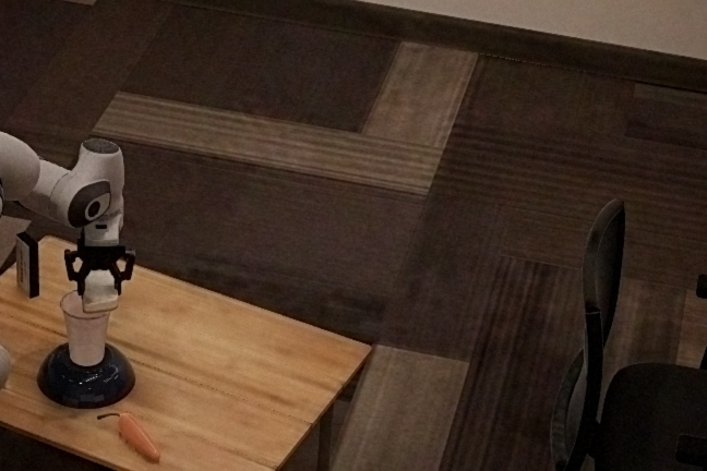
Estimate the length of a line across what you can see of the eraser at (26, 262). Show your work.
Real size ~ 14.3 cm
Opposite edges: (26, 232), (28, 297)
Apparent size = sqrt((28 - 26)**2 + (297 - 232)**2) = 65 px
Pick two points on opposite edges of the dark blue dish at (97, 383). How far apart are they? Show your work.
Real size ~ 19.6 cm
Opposite edges: (37, 374), (135, 376)
Apparent size = sqrt((135 - 37)**2 + (376 - 374)**2) = 98 px
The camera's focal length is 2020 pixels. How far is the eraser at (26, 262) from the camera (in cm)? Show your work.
Depth = focal length * real size / apparent size = 2020 * 14.3 / 65 = 444.4 cm
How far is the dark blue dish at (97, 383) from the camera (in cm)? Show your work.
Depth = focal length * real size / apparent size = 2020 * 19.6 / 98 = 404.0 cm
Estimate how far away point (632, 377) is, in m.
4.20
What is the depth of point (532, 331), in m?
5.17
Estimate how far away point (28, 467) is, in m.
4.62
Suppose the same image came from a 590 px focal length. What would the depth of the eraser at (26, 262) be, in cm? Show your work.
Depth = focal length * real size / apparent size = 590 * 14.3 / 65 = 129.8 cm
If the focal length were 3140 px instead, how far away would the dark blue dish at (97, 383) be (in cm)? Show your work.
Depth = focal length * real size / apparent size = 3140 * 19.6 / 98 = 628.0 cm
